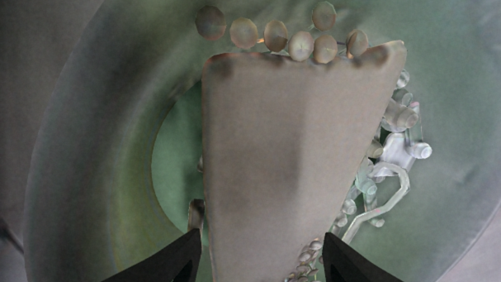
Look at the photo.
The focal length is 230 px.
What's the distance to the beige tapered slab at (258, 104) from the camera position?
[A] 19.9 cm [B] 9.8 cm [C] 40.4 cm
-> B
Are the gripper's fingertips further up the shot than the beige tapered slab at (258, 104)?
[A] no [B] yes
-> A
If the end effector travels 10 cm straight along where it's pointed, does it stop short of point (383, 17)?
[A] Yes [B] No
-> B
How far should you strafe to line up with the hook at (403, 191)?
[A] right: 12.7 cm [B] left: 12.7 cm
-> A
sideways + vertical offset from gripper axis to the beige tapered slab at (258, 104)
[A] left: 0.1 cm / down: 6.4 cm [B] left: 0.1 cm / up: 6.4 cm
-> B
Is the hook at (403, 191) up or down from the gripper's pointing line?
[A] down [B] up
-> A
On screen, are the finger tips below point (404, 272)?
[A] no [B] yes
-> A
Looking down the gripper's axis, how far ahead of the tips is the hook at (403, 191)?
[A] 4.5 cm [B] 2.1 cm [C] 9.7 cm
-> C
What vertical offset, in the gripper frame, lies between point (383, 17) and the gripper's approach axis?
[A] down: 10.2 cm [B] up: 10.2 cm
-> B
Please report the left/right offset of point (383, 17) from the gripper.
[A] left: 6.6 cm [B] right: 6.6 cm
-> B
